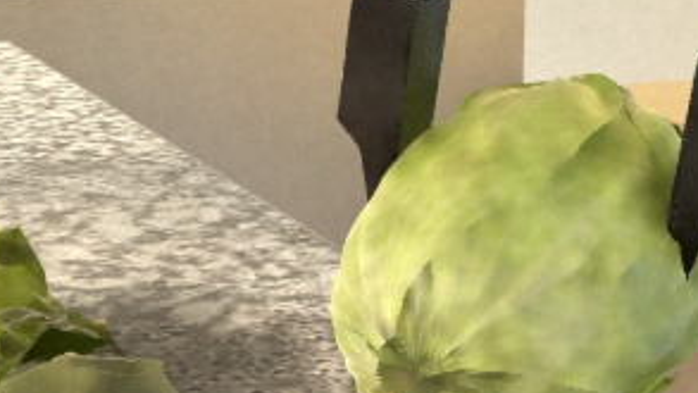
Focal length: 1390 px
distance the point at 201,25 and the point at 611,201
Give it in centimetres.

162.6 centimetres

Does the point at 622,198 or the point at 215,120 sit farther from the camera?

the point at 215,120

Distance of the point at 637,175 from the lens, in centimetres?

25.2 centimetres

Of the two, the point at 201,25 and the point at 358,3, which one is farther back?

the point at 201,25

